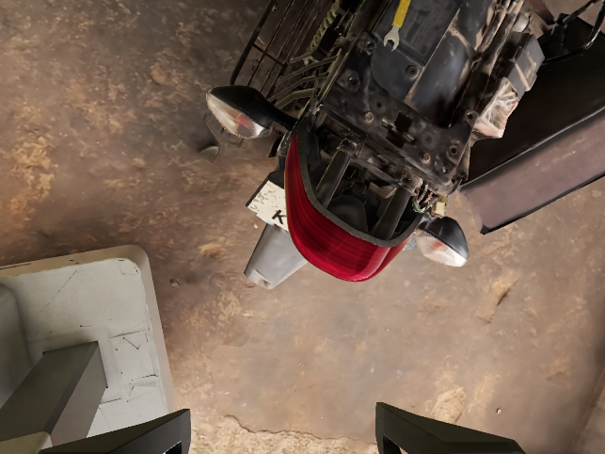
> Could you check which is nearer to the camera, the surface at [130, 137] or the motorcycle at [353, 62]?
The motorcycle at [353, 62].
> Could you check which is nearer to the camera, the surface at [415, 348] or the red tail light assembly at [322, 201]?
The red tail light assembly at [322, 201].
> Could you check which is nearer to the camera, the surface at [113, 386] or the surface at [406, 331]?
The surface at [113, 386].
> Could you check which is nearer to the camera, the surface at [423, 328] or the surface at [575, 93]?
The surface at [575, 93].
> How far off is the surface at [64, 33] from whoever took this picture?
46.1 inches.
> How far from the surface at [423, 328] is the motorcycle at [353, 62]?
47.1 inches.
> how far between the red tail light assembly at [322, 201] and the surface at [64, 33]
41.5 inches.
